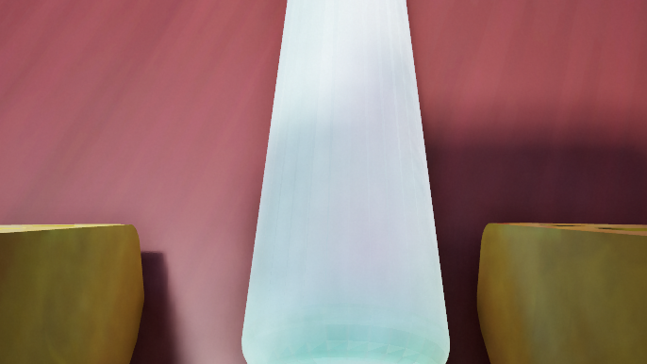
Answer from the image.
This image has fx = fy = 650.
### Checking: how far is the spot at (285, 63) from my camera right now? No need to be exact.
0.09 m

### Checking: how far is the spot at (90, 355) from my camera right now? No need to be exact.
0.07 m

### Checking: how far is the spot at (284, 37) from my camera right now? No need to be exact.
0.09 m

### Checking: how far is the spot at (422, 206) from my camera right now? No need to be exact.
0.07 m

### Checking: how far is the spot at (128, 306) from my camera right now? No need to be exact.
0.09 m

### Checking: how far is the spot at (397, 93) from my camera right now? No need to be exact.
0.08 m

